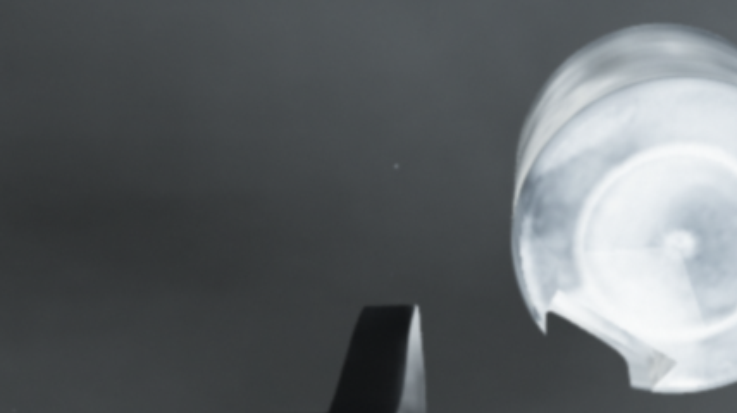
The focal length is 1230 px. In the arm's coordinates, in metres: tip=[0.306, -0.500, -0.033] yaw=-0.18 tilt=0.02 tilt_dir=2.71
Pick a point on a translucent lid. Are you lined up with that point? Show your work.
Translucent lid: pixel (713, 222)
Going straight down, the gripper lands at: (696, 230)
Offset right in the picture ≈ 0.003 m
Offset up in the picture ≈ 0.002 m
Picture right, in the arm's axes = (cos(yaw), sin(yaw)) = (cos(-0.18), sin(-0.18)) = (0.984, -0.179)
Picture up, in the arm's axes = (-sin(yaw), cos(yaw)) = (0.179, 0.984)
Move = offset right · picture right + offset up · picture up = 0.003 · (0.984, -0.179) + 0.002 · (0.179, 0.984) = (0.003, 0.001) m
New position = tip + move = (0.306, -0.500) + (0.003, 0.001) = (0.309, -0.499) m
Distance to move = √(0.003² + 0.001²) = 0.003 m
Lined up (within 0.02 m)? 0.003 < 0.02, so yes
